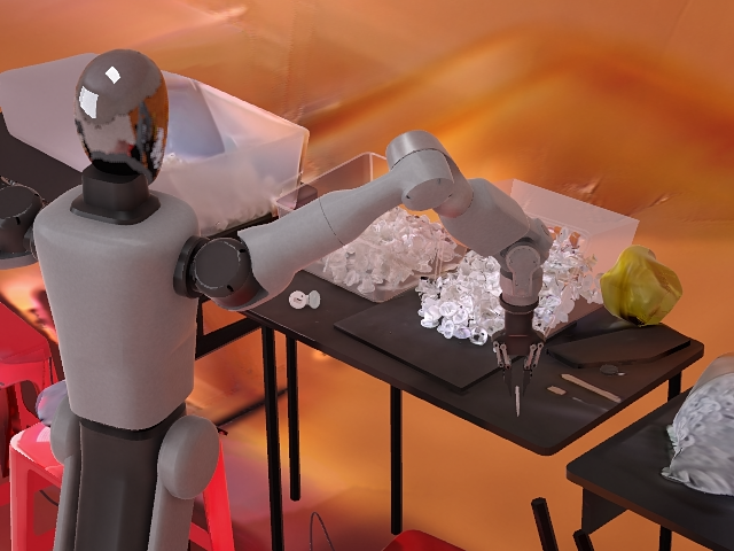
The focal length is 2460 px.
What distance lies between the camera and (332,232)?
3906 mm

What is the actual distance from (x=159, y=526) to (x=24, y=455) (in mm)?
666

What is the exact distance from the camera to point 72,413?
166.03 inches

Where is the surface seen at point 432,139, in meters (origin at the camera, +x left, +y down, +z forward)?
(-0.105, -0.217, 3.919)

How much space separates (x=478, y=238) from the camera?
13.335 feet

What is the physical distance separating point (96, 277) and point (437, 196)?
0.563 m

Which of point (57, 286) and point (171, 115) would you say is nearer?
point (57, 286)

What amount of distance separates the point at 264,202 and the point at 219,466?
0.562 m

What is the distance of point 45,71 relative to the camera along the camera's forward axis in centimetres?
558.0

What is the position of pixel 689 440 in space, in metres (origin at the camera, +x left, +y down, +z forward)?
(-0.550, 0.280, 4.189)

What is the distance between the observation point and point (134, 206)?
3968mm

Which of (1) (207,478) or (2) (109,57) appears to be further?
(1) (207,478)

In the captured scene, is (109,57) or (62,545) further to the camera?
(62,545)

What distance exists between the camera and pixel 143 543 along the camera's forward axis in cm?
420.1

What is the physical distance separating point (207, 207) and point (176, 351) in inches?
36.42

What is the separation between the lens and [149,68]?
392.2 cm

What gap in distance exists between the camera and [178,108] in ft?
17.411
